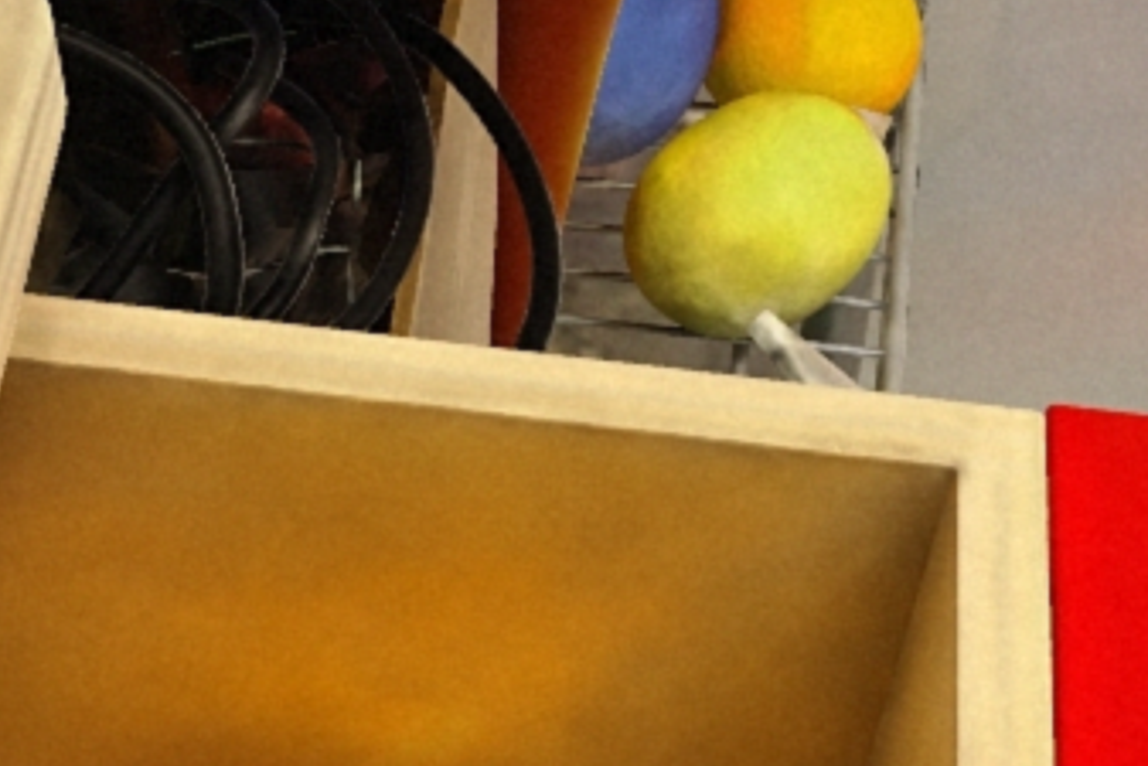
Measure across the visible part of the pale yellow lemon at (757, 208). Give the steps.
Real size: about 7.3 cm
Endpoints: (739, 340), (774, 88)
Size in pixels = sqrt((774 - 739)^2 + (340 - 88)^2) = 254 px
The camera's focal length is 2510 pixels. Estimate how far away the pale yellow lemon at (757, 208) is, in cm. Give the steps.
Depth = focal length * real size / size in pixels = 2510 * 7.3 / 254 = 72.1 cm
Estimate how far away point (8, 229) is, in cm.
14.6
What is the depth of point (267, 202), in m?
0.53
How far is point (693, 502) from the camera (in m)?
0.16
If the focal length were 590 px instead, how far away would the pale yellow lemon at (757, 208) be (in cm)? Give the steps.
Depth = focal length * real size / size in pixels = 590 * 7.3 / 254 = 17.0 cm
